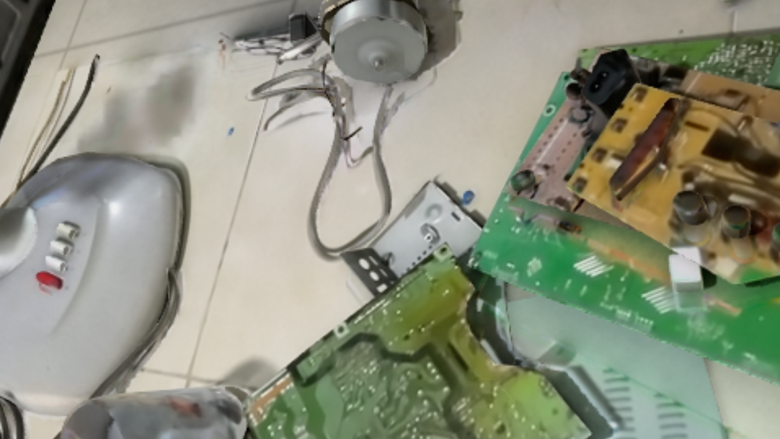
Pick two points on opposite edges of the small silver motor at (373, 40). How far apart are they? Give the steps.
Physical size ≈ 10.6 cm
Opposite edges: (323, 2), (414, 72)
Size in the image = √((414 - 323)² + (72 - 2)²) = 115 px
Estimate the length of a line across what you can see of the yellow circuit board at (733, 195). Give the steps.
Physical size ≈ 9.5 cm
Opposite edges: (712, 272), (755, 117)
Size in the image = √((755 - 712)² + (272 - 117)²) = 161 px
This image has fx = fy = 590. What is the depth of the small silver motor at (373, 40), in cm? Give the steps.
Depth = focal length × physical size / size in the image = 590 × 10.6 / 115 = 54.4 cm
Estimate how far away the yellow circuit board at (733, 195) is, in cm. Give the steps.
Depth = focal length × physical size / size in the image = 590 × 9.5 / 161 = 34.8 cm
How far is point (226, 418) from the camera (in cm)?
52.2
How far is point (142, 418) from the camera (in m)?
0.462
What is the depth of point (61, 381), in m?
0.652
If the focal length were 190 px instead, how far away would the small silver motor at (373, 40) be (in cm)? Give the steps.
Depth = focal length × physical size / size in the image = 190 × 10.6 / 115 = 17.5 cm
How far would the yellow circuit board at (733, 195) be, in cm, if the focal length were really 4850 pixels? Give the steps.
Depth = focal length × physical size / size in the image = 4850 × 9.5 / 161 = 286.2 cm
